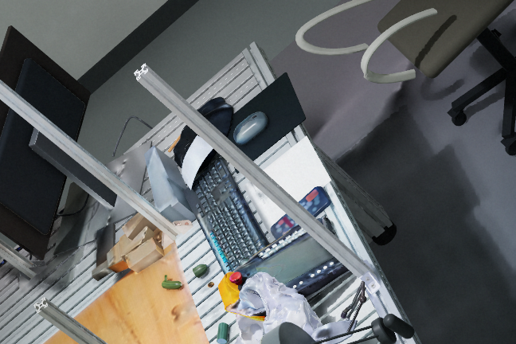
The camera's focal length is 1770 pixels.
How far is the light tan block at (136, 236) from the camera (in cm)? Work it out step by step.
Actual size ≈ 9.5 cm
Endpoints: (120, 250), (148, 227)
Apparent size = √((148 − 120)² + (250 − 227)²) = 36 px
Depth = focal length × actual size / apparent size = 1770 × 9.5 / 36 = 467.1 cm
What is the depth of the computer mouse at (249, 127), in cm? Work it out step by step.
Actual size ≈ 10.1 cm
Endpoints: (235, 140), (265, 115)
Apparent size = √((265 − 235)² + (140 − 115)²) = 39 px
Depth = focal length × actual size / apparent size = 1770 × 10.1 / 39 = 458.4 cm
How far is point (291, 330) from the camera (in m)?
3.76
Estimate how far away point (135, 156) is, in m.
4.81
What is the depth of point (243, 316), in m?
4.01
